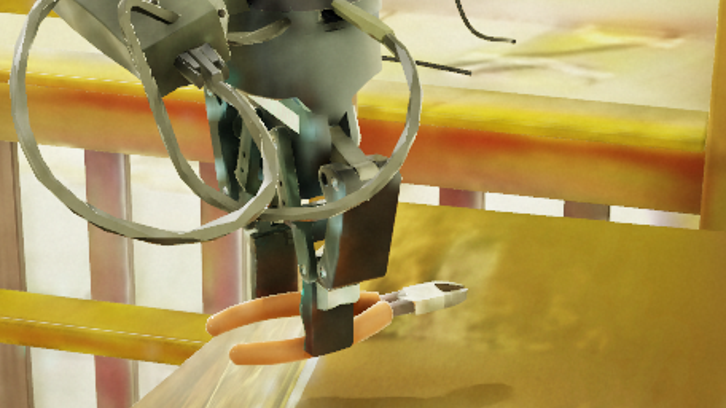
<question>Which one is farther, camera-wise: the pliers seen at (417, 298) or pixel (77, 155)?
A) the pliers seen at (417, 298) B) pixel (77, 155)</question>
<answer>B</answer>
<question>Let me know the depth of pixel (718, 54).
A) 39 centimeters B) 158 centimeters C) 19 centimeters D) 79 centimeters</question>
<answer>B</answer>
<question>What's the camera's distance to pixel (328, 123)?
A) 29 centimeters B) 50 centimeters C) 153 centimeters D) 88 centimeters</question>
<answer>D</answer>
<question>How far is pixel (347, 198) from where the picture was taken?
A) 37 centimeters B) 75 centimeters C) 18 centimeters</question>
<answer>B</answer>
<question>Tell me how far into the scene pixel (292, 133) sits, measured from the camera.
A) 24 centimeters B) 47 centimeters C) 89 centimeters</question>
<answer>C</answer>
